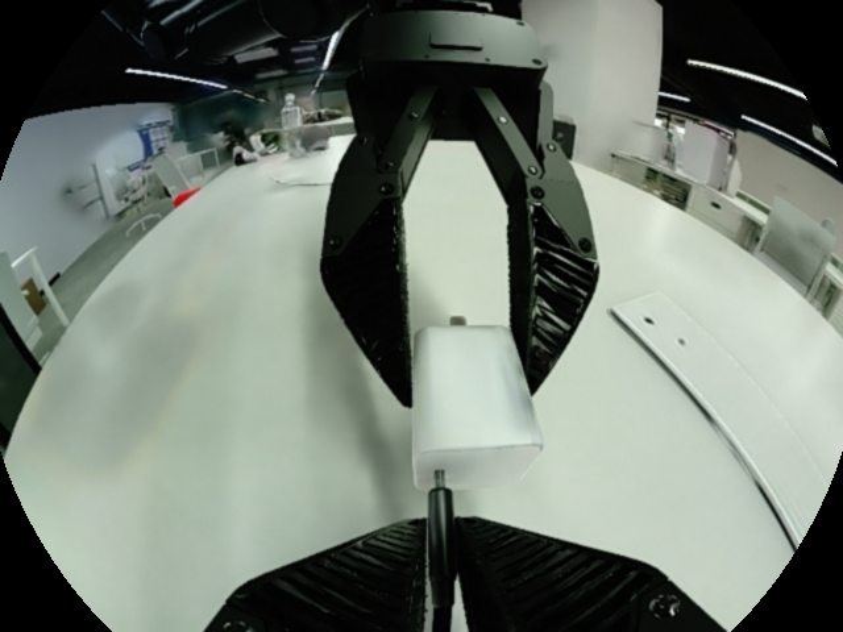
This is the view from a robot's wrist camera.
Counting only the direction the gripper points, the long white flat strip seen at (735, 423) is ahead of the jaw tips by 0.047 meters.
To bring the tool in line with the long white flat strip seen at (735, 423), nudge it right.
